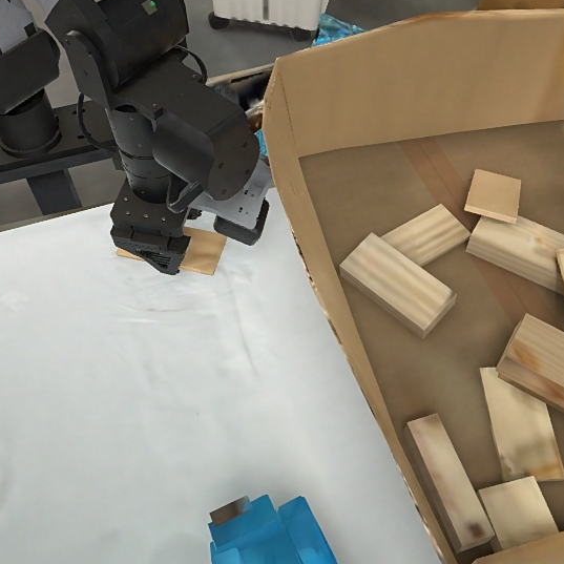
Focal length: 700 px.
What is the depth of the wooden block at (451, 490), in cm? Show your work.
True span ≈ 9.9 cm
Endpoints: (420, 418), (476, 545)
Span in pixels = √((476 − 420)² + (545 − 418)²) = 139 px
Distance = focal length × true span / span in pixels = 700 × 9.9 / 139 = 49.9 cm
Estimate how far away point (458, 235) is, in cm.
67.0
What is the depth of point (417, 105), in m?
0.72
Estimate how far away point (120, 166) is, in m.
0.59
